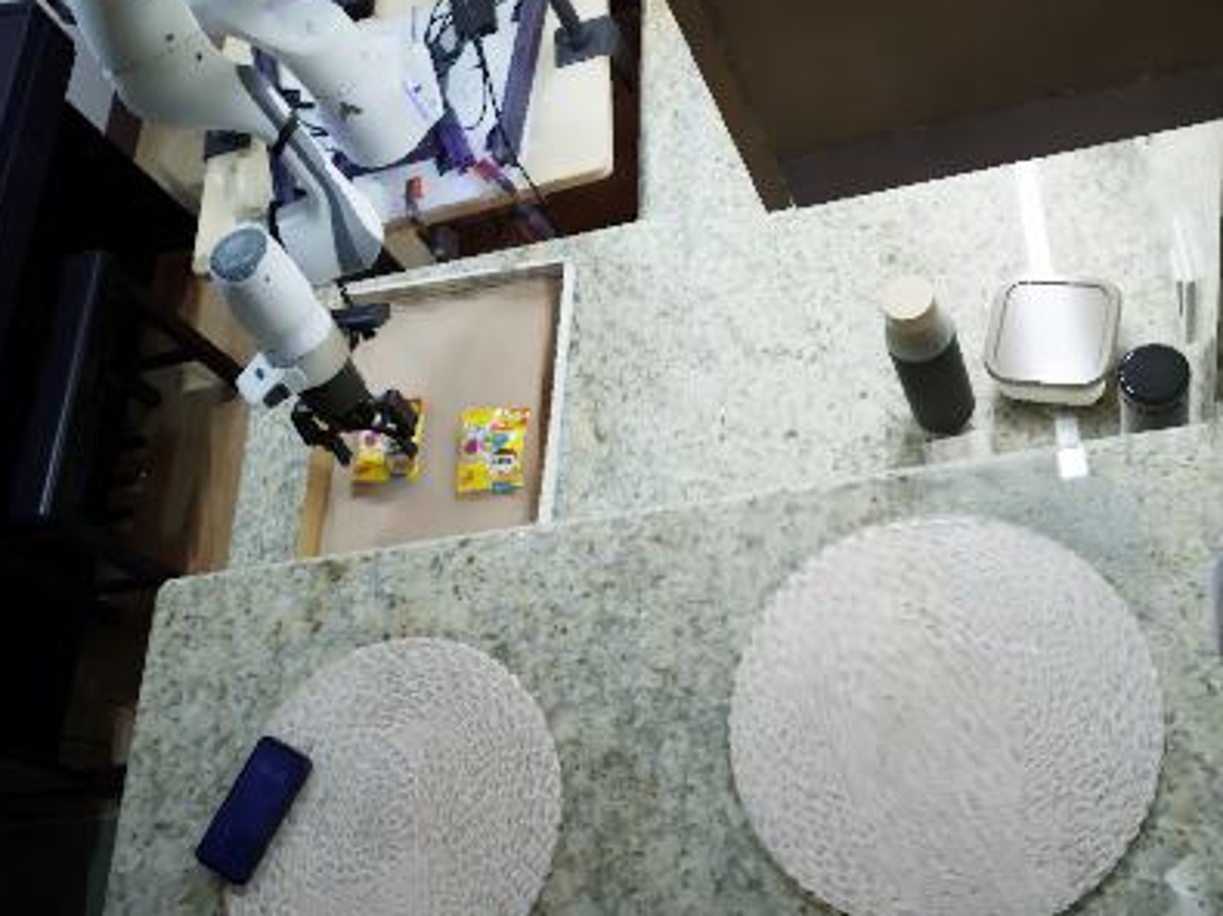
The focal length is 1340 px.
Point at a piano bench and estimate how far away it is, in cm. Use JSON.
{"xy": [38, 360], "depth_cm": 252.3}
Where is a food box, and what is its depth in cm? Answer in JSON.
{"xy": [1041, 363], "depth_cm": 139.5}
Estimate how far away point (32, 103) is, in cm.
255.7
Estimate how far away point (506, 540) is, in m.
1.452
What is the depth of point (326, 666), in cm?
145.1
